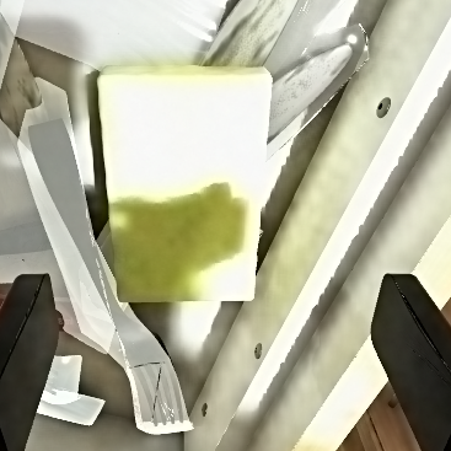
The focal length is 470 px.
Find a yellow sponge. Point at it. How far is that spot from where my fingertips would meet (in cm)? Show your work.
Where the fingertips would meet: pixel (212, 277), depth: about 12.6 cm
Yellow sponge: pixel (167, 214), depth: about 20.8 cm
Forward = object depth - fingertip depth = 20.8 - 12.6 = 8.2 cm
Right of the fingertips: about -1.6 cm
Down from the fingertips: about -1.6 cm
Total distance = sqrt(forward^2 + right^2 + down^2) = sqrt(8.2^2 + (-1.6)^2 + (-1.6)^2) = 8.5 cm
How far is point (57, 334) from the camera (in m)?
0.12
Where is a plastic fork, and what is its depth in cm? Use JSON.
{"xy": [85, 283], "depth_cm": 23.2}
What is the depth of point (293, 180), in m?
0.23
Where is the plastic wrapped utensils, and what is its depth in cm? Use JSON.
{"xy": [277, 22], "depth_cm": 18.2}
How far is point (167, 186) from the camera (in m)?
0.20
